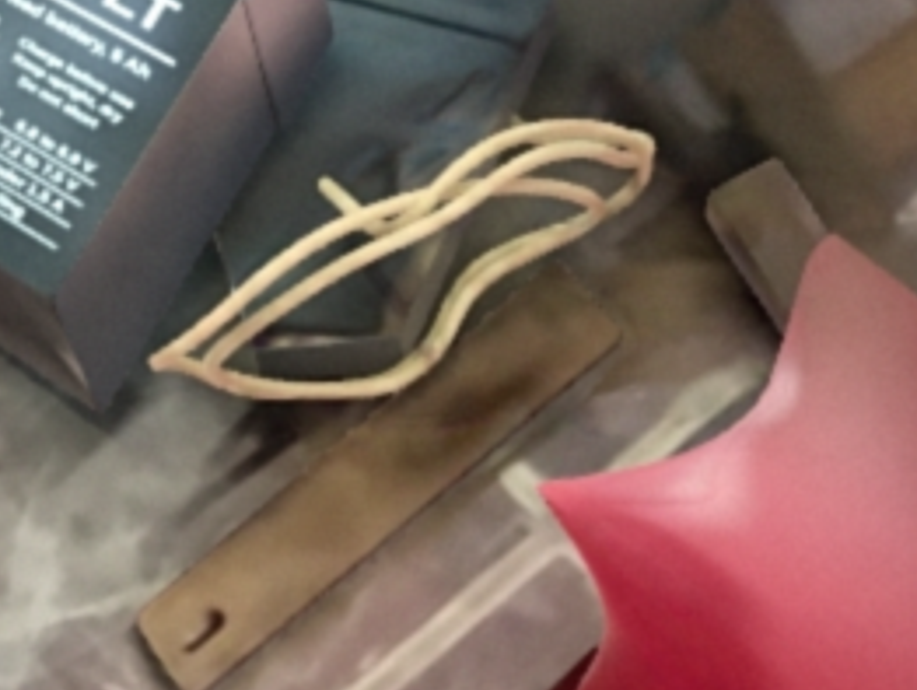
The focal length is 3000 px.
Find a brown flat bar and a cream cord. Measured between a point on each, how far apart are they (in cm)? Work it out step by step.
Brown flat bar: pixel (386, 460), depth ~ 65.6 cm
Cream cord: pixel (348, 390), depth ~ 65.3 cm
Difference in the image plane ~ 1.8 cm
Depth difference = 65.6 - 65.3 = 0.3 cm
Straight-line distance = sqrt(difference in the image plane**2 + depth difference**2) = sqrt(1.8**2 + 0.3**2) = 1.8 cm
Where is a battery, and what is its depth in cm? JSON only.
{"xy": [29, 113], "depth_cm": 62.8}
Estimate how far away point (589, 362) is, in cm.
66.2
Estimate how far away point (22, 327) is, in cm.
64.5
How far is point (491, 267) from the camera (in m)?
0.67
